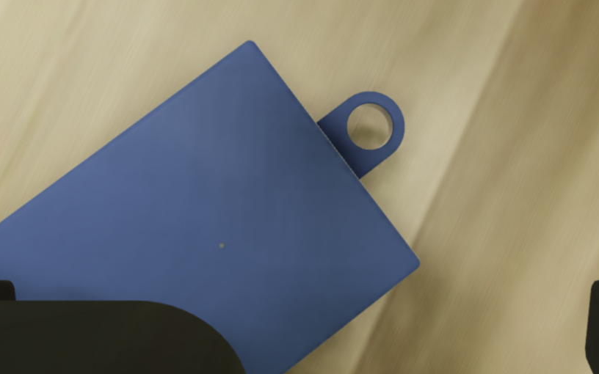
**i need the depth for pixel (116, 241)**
161 millimetres

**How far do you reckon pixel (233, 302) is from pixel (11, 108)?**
99 millimetres

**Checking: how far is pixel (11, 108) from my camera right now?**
205 millimetres

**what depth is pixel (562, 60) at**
217 millimetres

